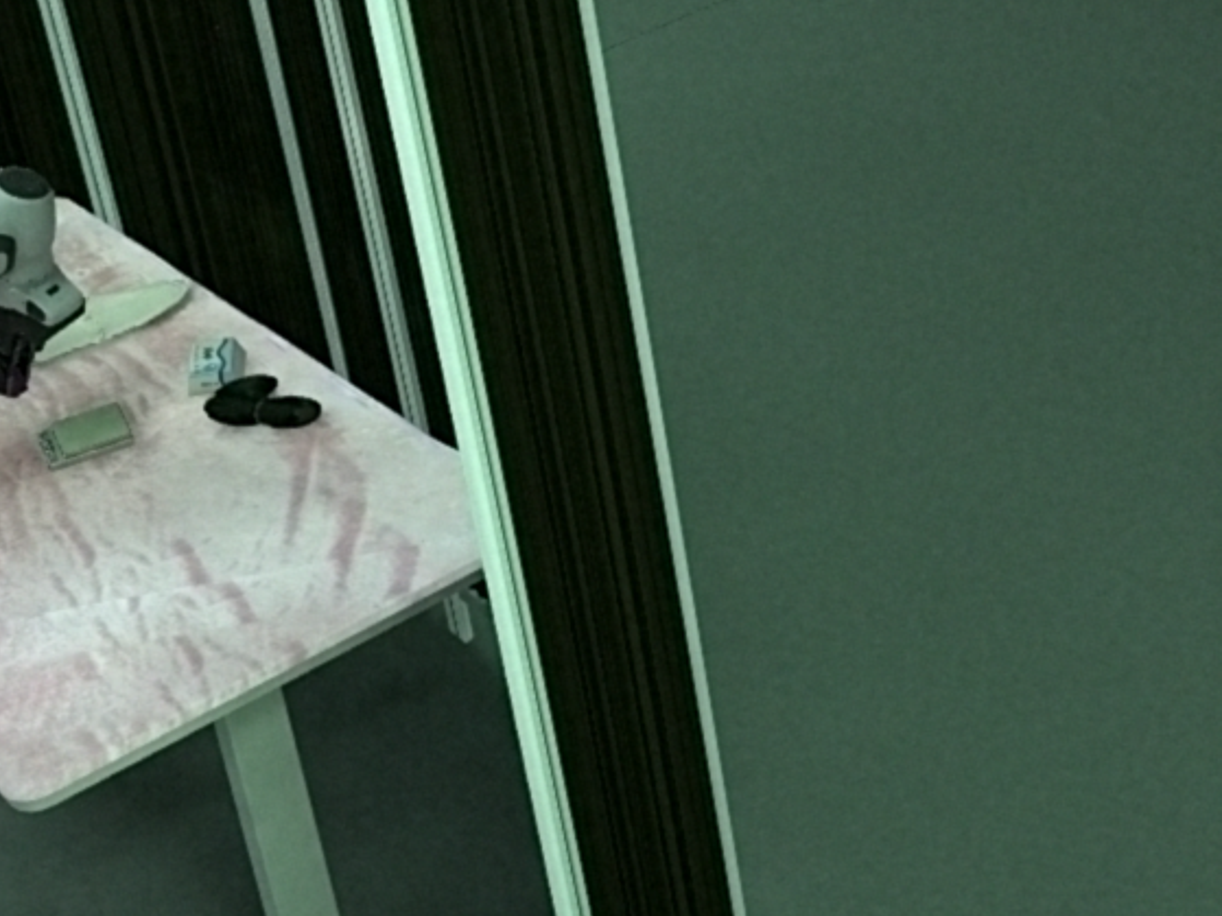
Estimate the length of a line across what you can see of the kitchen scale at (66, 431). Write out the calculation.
Actual span: about 11.5 cm
Edges: (43, 450), (126, 422)
Span in pixels = sqrt((126 - 43)^2 + (450 - 422)^2) = 88 px
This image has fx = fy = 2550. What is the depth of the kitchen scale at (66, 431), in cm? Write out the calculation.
Distance from the camera = focal length * actual span / span in pixels = 2550 * 11.5 / 88 = 333.2 cm
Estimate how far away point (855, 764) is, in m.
3.66
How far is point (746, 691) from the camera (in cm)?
385.6
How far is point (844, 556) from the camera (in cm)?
412.0
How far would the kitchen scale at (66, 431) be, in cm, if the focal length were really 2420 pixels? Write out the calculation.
Distance from the camera = focal length * actual span / span in pixels = 2420 * 11.5 / 88 = 316.2 cm
